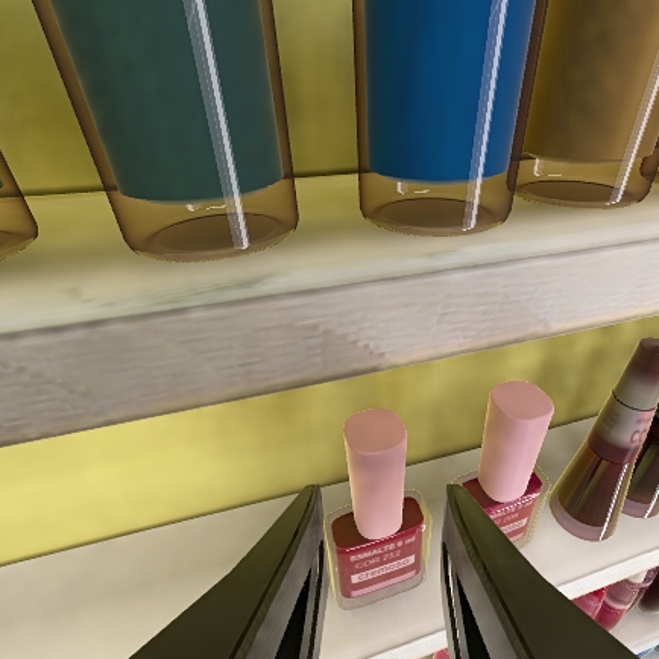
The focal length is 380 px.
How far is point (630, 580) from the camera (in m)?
0.210
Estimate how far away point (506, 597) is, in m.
0.053
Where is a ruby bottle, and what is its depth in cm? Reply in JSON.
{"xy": [394, 559], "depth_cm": 13.1}
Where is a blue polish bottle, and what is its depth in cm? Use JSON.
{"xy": [439, 131], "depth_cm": 5.4}
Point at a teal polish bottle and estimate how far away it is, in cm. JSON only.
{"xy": [195, 140], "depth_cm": 4.8}
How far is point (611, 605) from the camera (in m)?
0.223
